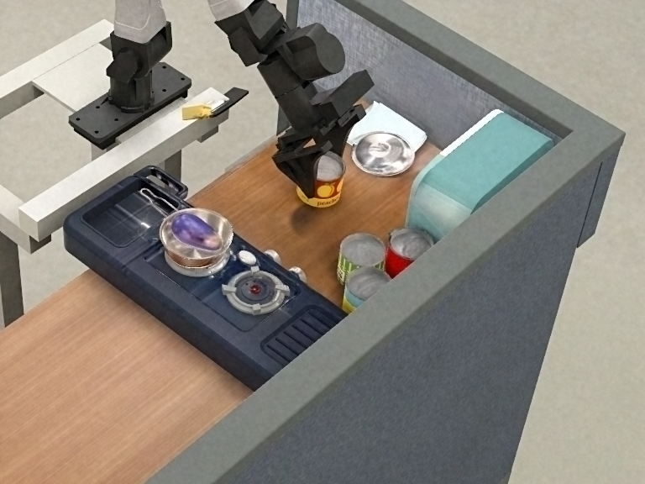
[request] Does the gap between the lens and pixel (85, 183) exceed 4 meters? Return JSON.
[reply] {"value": false}
[request] Does the gap between the lens and the silver metal pot lid at (379, 152) exceed 1 meter? Return JSON.
[reply] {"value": true}
[request] Does the gap between the lens and pixel (57, 336) exceed 4 meters? Return JSON.
[reply] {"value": false}
[request] Does the gap between the lens and the light blue cloth at (387, 122) exceed 4.7 meters? Return JSON.
[reply] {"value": false}
